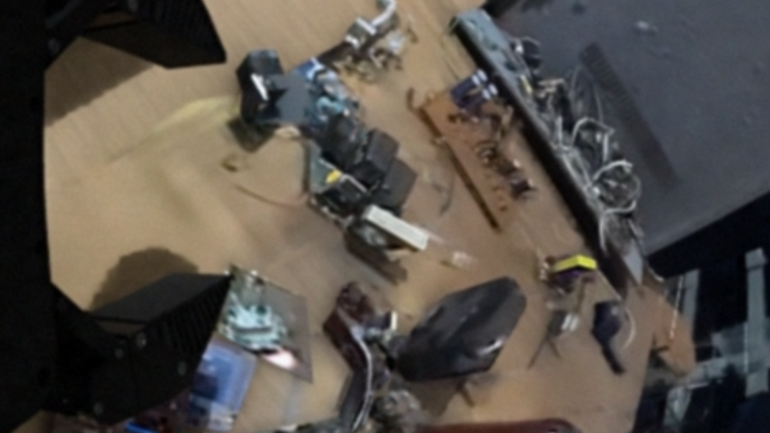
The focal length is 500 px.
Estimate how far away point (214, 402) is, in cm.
25.8
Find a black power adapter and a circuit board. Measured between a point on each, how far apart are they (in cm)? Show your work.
Black power adapter: pixel (479, 326), depth ≈ 31.6 cm
Circuit board: pixel (252, 298), depth ≈ 30.0 cm
Offset across the image ≈ 14.6 cm
Depth offset = 31.6 − 30.0 = 1.6 cm
Straight-line distance = √(offset across the image² + depth offset²) = √(14.6² + 1.6²) = 14.7 cm
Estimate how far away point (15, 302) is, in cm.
6.2
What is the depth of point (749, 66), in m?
0.489
